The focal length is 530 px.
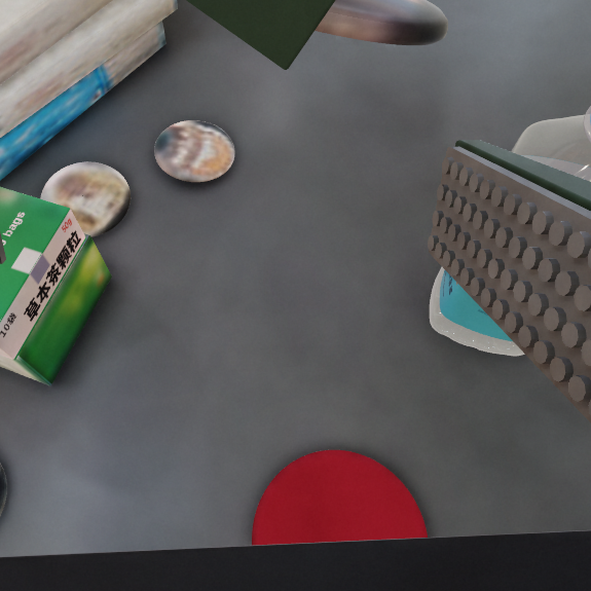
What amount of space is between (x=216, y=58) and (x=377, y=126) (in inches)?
5.58

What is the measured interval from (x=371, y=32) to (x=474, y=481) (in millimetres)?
256

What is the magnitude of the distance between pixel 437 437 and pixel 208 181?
8.72 inches

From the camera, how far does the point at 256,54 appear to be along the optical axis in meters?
0.428

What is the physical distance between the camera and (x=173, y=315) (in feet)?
1.048

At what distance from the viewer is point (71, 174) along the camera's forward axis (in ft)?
1.159

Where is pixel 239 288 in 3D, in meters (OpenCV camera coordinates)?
(-0.036, -0.004, 0.331)

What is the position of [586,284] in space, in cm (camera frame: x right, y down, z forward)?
(3.5, -0.1, 6.8)

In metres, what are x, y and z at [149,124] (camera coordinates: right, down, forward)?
(-0.110, -0.126, 0.389)

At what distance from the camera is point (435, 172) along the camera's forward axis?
381 mm

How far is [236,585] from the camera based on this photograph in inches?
0.80

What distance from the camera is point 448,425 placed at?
299 mm

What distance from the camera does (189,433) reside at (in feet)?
0.941

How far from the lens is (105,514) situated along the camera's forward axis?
0.264 meters

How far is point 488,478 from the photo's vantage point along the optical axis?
0.287m
